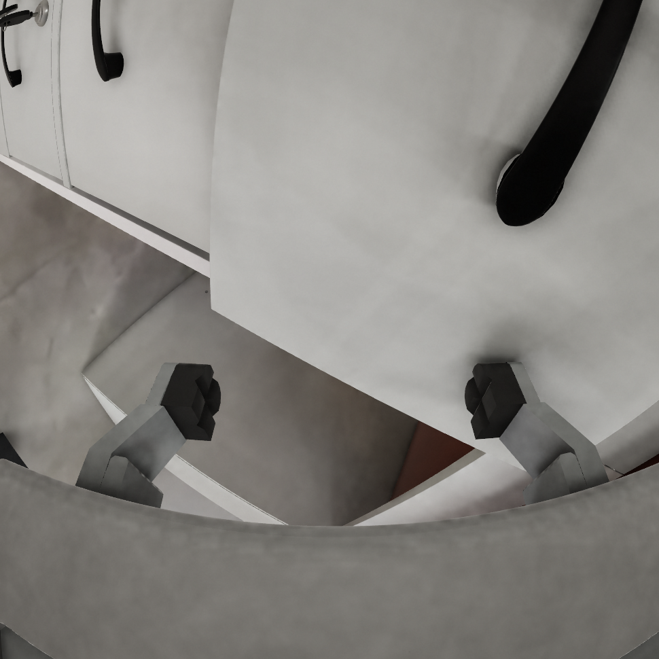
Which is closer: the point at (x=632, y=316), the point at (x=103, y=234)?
The point at (x=632, y=316).
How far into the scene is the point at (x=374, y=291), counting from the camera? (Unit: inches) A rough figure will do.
Around 4 inches.
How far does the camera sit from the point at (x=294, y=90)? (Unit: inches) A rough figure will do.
Around 3 inches.
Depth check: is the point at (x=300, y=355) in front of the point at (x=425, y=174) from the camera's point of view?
No.
